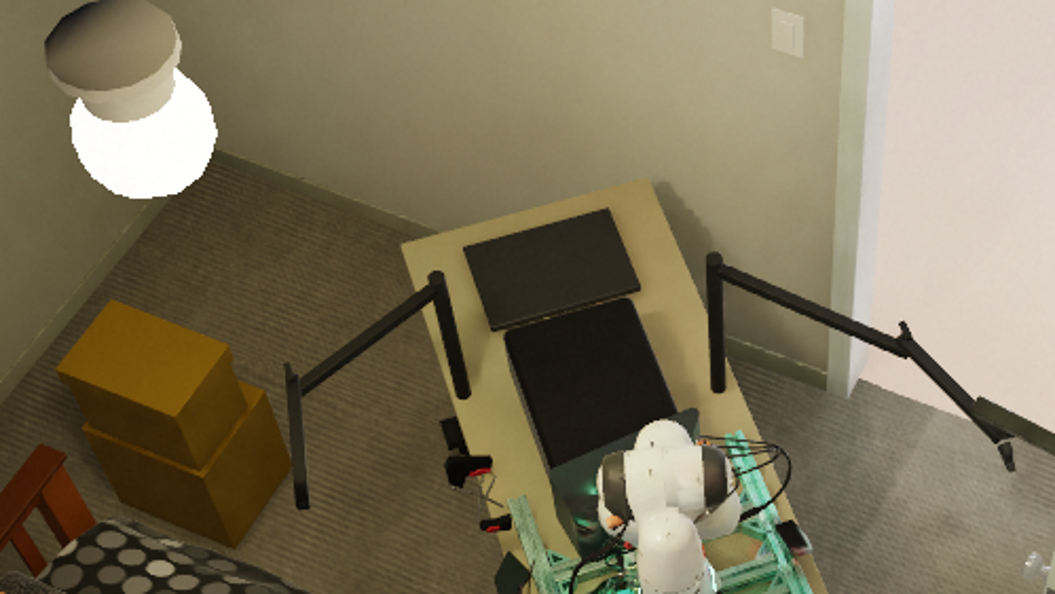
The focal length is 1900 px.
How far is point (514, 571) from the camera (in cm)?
378.4
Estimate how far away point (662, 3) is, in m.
4.012
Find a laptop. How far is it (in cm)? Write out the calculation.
Position in the image: (519, 269)
Edge pixels: (477, 289), (625, 248)
Size in pixels = √((625 − 477)² + (289 − 248)²) = 154 px
Actual size ≈ 33.7 cm
Distance = focal length × actual size ÷ size in pixels = 1900 × 33.7 ÷ 154 = 415.8 cm
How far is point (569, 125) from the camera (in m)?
4.486
